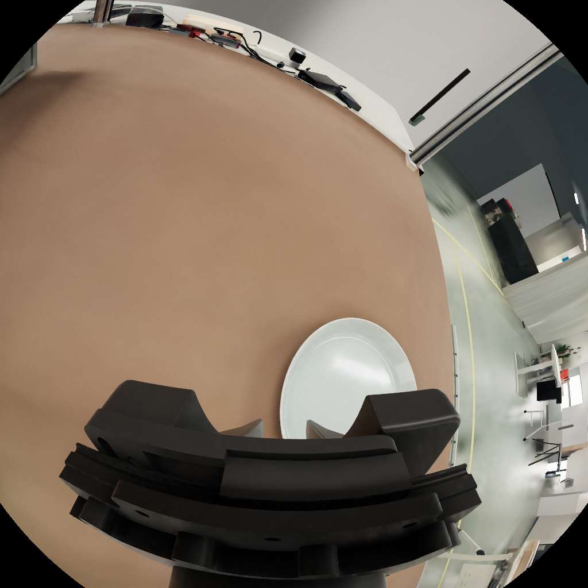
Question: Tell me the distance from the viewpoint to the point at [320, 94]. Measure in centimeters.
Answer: 52.5 centimeters

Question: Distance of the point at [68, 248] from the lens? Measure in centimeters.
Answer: 15.4 centimeters

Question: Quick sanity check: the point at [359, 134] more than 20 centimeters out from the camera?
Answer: yes

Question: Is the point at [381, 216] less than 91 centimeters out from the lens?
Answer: yes

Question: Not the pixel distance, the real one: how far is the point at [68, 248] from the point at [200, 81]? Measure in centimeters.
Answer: 40.7 centimeters

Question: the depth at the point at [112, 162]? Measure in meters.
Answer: 0.199 meters

